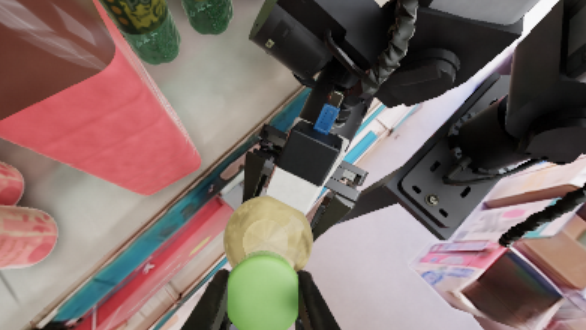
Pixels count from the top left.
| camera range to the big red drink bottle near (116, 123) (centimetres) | 16.9 |
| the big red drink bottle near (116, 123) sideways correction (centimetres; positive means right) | -10.1 |
